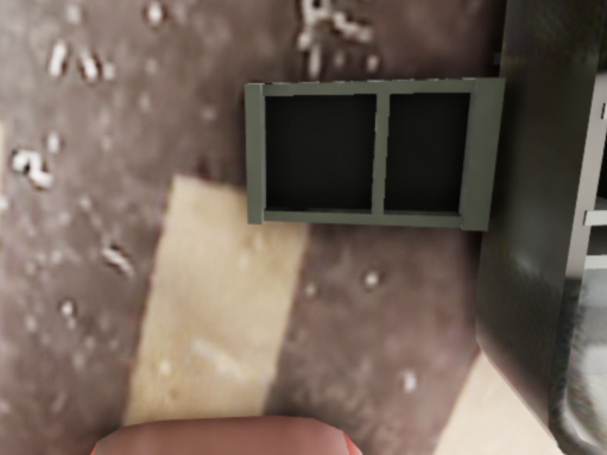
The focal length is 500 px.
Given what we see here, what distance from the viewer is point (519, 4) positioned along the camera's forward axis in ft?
0.276

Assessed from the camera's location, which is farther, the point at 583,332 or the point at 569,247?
the point at 583,332

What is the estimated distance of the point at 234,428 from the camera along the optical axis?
11.0 centimetres

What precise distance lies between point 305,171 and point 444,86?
0.027m

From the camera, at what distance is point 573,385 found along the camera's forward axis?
3.99 inches

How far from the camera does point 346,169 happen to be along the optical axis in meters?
0.093

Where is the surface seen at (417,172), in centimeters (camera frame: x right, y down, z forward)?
(1.9, -1.0, 9.3)

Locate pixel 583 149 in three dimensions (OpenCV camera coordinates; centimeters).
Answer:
(3.5, -1.0, 7.1)

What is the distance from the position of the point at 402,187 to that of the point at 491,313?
28mm

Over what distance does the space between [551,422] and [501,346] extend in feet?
0.049

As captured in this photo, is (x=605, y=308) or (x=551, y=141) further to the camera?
(x=605, y=308)

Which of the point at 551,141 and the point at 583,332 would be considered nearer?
the point at 551,141

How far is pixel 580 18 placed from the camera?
0.231 feet

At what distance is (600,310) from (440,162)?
4.9 centimetres

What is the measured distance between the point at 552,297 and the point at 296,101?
51 mm

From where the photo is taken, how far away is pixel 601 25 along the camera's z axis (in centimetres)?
6.7

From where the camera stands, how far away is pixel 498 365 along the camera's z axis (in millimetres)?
98

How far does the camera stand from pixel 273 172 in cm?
9.4

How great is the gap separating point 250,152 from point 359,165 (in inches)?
0.78

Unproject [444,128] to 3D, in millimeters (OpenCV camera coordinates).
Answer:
(23, -17, 90)

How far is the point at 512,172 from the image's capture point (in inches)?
3.48
